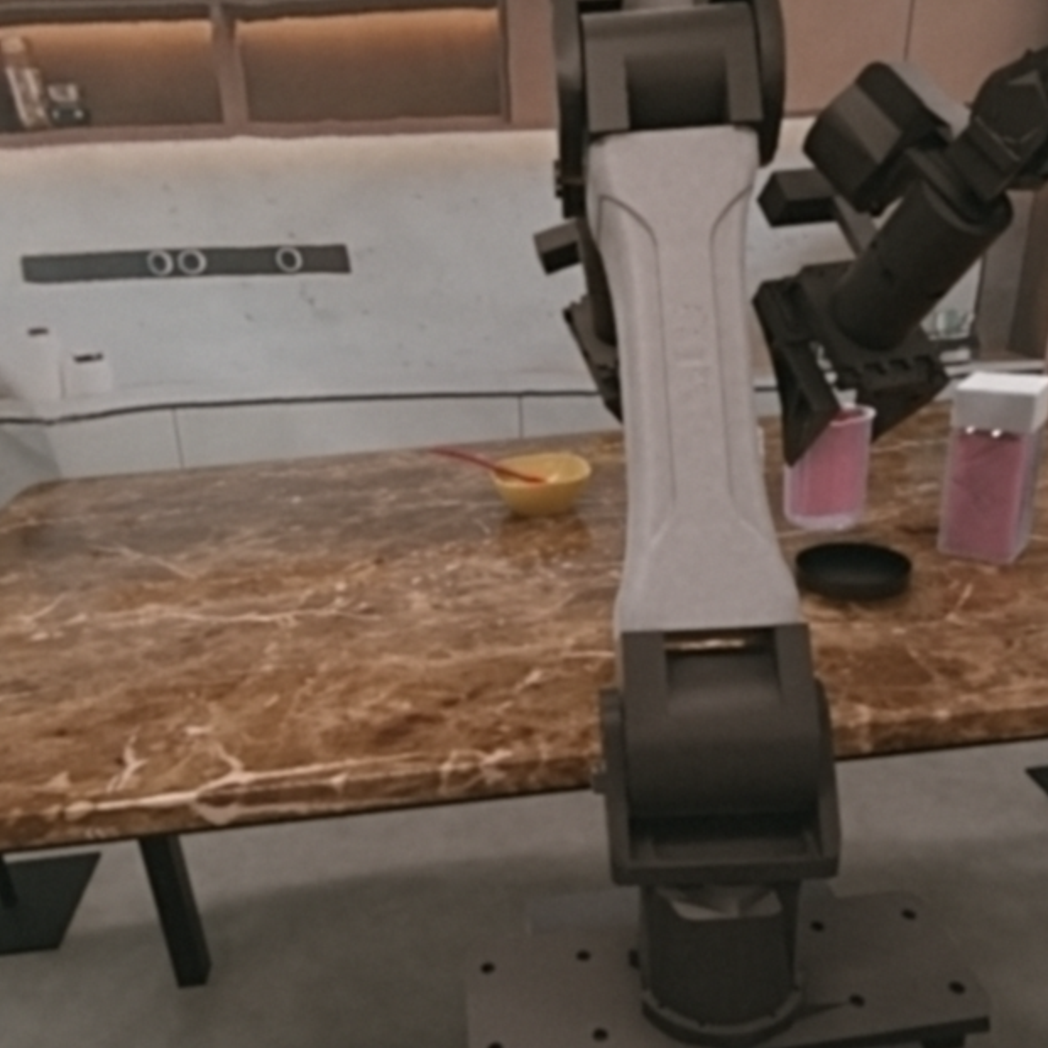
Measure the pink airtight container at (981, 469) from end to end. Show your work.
True size ≈ 10.3 cm
Endpoints: (978, 559), (998, 431)
Size in pixels = √((998 − 978)² + (559 − 431)²) = 130 px
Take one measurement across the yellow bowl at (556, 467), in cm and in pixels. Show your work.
True size ≈ 8.6 cm
Endpoints: (496, 489), (588, 479)
Size in pixels = √((588 − 496)² + (489 − 479)²) = 93 px
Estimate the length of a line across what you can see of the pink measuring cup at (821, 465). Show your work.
True size ≈ 5.0 cm
Endpoints: (796, 463), (867, 470)
Size in pixels = √((867 − 796)² + (470 − 463)²) = 71 px
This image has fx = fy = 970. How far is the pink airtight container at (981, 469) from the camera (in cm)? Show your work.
Distance = focal length × true size / size in pixels = 970 × 10.3 / 130 = 76.9 cm
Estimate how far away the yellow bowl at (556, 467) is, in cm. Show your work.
Distance = focal length × true size / size in pixels = 970 × 8.6 / 93 = 89.7 cm
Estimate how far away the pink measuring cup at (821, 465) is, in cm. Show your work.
Distance = focal length × true size / size in pixels = 970 × 5.0 / 71 = 68.3 cm
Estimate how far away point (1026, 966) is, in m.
1.322
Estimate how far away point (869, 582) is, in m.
0.734
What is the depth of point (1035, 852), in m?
1.526
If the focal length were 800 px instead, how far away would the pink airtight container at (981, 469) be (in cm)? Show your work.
Distance = focal length × true size / size in pixels = 800 × 10.3 / 130 = 63.4 cm
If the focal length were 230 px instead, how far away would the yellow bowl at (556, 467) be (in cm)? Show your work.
Distance = focal length × true size / size in pixels = 230 × 8.6 / 93 = 21.3 cm
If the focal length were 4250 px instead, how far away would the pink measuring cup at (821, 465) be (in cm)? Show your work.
Distance = focal length × true size / size in pixels = 4250 × 5.0 / 71 = 299.3 cm
